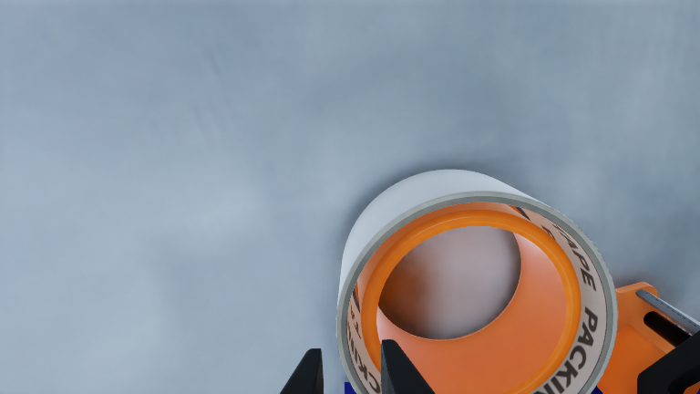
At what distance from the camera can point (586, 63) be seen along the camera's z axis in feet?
0.547

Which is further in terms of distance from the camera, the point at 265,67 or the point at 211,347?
the point at 211,347

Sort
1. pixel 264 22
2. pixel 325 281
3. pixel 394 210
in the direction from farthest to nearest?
pixel 325 281 → pixel 264 22 → pixel 394 210

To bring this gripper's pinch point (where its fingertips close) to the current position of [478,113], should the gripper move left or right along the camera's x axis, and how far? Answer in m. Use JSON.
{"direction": "right", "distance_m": 0.048}

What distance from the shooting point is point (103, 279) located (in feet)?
0.598

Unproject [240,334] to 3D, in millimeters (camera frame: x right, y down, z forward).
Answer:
(-46, 57, 189)

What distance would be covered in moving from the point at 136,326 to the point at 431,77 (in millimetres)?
154

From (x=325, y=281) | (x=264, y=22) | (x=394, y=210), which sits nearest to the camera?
(x=394, y=210)

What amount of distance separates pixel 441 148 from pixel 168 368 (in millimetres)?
145

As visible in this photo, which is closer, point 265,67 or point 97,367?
point 265,67

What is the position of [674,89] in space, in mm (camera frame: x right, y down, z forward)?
(121, -40, 170)

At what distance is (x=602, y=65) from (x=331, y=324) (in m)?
0.144

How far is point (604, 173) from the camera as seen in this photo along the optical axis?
176 millimetres

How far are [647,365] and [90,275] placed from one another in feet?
0.706

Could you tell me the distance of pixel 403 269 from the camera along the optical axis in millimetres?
184

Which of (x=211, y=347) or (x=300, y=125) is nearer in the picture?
(x=300, y=125)

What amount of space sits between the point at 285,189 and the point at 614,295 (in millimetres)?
115

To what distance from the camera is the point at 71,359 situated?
0.190m

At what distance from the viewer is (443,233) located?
181mm

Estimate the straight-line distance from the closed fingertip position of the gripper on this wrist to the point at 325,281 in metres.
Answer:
0.077

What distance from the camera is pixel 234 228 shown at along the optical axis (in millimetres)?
179

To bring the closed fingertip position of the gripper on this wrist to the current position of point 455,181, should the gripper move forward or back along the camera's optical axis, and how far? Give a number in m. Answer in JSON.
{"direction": "forward", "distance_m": 0.035}

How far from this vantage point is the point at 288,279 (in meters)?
0.184

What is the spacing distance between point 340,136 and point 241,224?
0.171ft

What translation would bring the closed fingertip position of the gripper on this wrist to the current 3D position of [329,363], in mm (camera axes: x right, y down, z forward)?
(-9, 30, 84)

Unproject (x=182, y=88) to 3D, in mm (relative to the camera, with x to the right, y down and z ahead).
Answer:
(-61, -40, 166)

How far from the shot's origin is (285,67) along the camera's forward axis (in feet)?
0.542
